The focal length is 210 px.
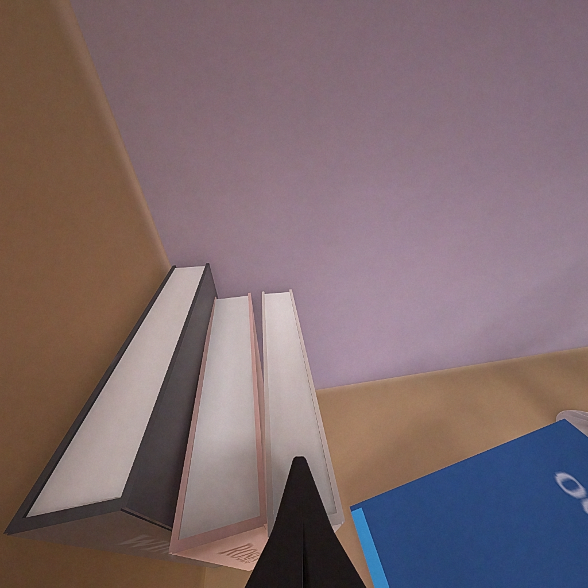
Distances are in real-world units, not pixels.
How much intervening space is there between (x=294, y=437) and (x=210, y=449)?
0.137 feet

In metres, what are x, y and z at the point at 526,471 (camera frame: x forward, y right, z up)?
(0.201, 0.226, -0.172)

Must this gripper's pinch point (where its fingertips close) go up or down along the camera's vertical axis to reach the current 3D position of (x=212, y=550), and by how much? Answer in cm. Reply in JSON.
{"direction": "down", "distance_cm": 3.9}

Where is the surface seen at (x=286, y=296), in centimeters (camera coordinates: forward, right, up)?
(20.8, -0.8, -0.3)

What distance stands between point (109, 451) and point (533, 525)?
32.4cm

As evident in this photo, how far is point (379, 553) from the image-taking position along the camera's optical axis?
0.637 ft

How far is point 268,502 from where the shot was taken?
8.8 cm

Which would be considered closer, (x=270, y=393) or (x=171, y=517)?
(x=171, y=517)

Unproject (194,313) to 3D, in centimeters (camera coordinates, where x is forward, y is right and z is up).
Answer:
(13.9, -6.7, -1.3)

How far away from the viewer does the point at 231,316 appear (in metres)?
0.181

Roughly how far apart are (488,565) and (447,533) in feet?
0.092

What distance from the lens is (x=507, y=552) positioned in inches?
6.79

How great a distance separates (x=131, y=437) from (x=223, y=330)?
92mm

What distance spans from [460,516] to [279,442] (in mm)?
228

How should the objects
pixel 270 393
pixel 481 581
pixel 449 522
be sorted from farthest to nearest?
pixel 449 522 > pixel 481 581 > pixel 270 393

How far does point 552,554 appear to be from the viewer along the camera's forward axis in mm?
165

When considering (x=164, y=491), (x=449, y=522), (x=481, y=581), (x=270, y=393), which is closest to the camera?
(x=164, y=491)

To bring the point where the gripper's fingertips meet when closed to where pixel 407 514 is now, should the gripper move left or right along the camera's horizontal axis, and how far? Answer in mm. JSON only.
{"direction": "right", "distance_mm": 110}

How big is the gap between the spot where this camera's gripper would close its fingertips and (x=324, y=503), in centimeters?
2.0

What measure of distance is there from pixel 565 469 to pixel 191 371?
34.4 cm

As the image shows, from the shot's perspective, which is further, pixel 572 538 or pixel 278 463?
pixel 572 538

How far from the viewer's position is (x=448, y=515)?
0.197 m

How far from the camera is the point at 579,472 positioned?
7.48 inches

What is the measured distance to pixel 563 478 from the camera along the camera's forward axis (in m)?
0.191

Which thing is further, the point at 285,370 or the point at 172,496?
the point at 285,370

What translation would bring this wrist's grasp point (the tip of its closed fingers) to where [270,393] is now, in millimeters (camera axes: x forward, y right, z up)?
(41, -17, 12)

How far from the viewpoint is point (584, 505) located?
0.177 m
